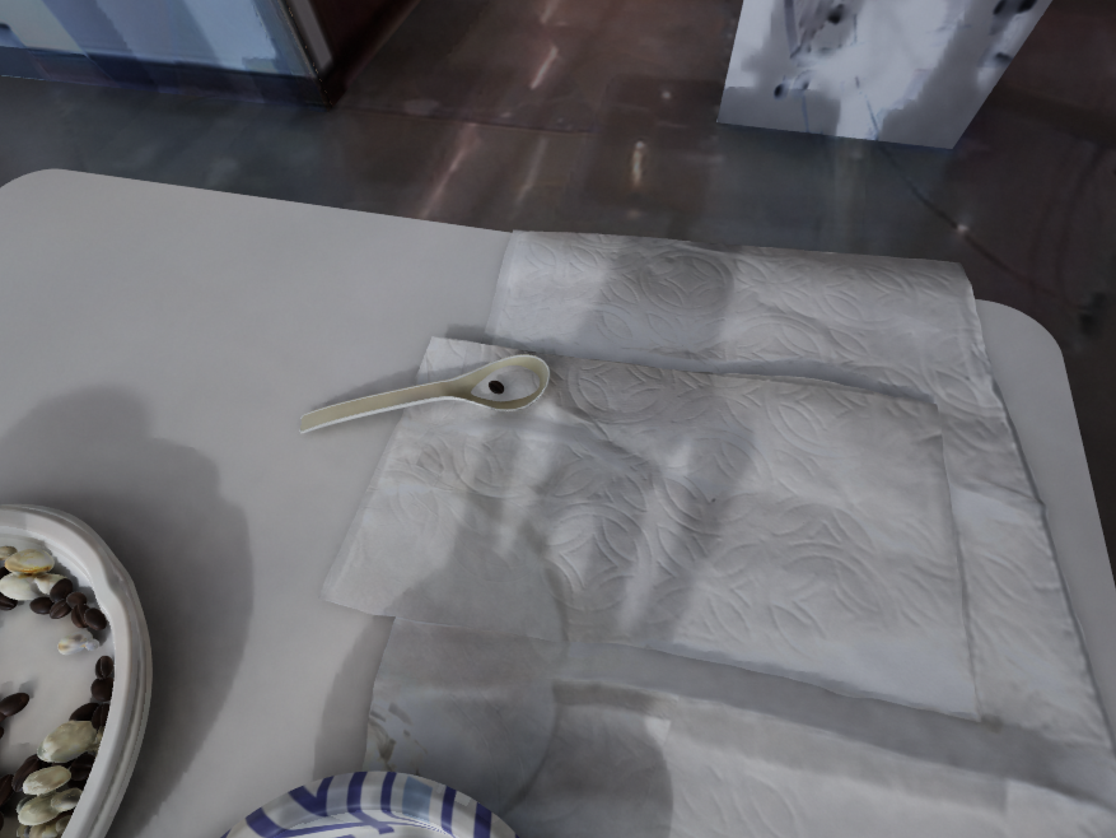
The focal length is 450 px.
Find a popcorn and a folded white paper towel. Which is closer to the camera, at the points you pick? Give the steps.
Popcorn: pixel (40, 800), depth ≈ 17.3 cm
Folded white paper towel: pixel (708, 517), depth ≈ 21.8 cm
Depths: 17.3 < 21.8
Answer: popcorn
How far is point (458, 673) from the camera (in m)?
0.193
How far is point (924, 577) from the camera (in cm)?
20.2
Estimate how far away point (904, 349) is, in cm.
25.6
